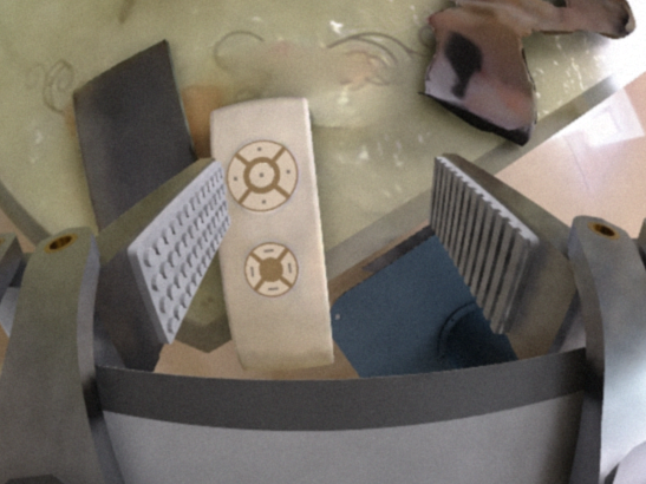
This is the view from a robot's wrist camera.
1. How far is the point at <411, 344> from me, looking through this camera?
~0.706 m.
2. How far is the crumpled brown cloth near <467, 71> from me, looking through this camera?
~0.156 m.
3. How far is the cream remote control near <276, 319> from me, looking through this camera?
~0.152 m.
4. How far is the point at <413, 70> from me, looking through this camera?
~0.165 m.
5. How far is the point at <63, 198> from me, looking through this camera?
~0.169 m.
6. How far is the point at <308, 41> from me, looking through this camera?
~0.163 m.
